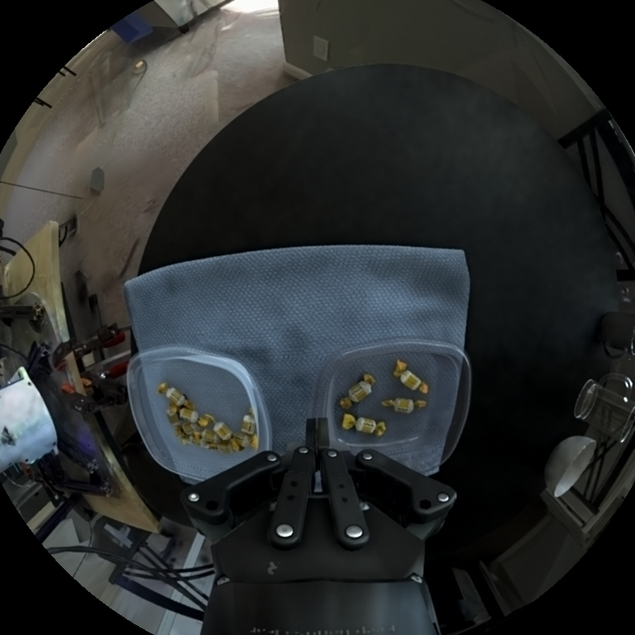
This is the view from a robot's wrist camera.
the point at (381,193) observed depth = 10.1 inches
the clear glass mug at (580,410) z-depth = 11.6 inches
viewer distance to the sweet at (411,380) = 10.3 inches
depth to the white bowl at (557,455) = 11.4 inches
sensor-to-point at (312,264) distance = 10.2 inches
the point at (143,198) distance from lens = 36.6 inches
closest to lens, the point at (269,478) or the point at (289,275) = The point at (269,478)
depth of the point at (514,405) = 11.8 inches
